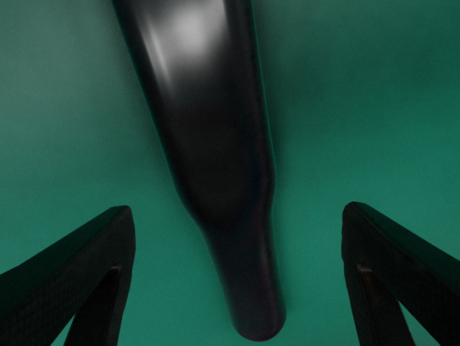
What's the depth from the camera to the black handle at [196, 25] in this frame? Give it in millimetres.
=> 104 mm.
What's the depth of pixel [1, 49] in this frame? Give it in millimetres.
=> 117 mm.
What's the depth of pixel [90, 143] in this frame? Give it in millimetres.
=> 139 mm.
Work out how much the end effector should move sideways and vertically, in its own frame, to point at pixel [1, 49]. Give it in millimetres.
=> 78 mm left, 35 mm up.
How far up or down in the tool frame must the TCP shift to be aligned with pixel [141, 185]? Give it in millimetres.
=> 25 mm down.
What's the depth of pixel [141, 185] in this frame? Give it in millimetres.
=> 152 mm.
